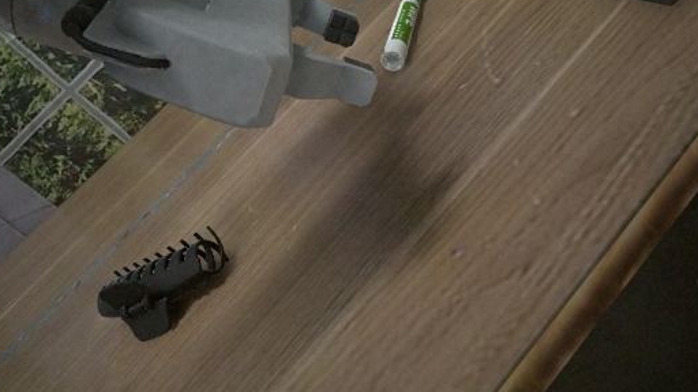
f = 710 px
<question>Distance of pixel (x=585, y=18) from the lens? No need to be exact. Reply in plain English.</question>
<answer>Close to 17 inches.</answer>
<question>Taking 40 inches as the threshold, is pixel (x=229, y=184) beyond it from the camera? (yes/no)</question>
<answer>No</answer>
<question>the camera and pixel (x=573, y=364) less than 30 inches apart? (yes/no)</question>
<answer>No</answer>
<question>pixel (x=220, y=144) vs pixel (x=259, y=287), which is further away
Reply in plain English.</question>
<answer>Pixel (x=220, y=144).</answer>
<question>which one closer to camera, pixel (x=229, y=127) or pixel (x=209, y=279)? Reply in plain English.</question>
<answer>Pixel (x=209, y=279) is closer to the camera.</answer>
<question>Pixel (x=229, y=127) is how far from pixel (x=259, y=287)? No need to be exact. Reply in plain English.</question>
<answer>approx 11 inches</answer>
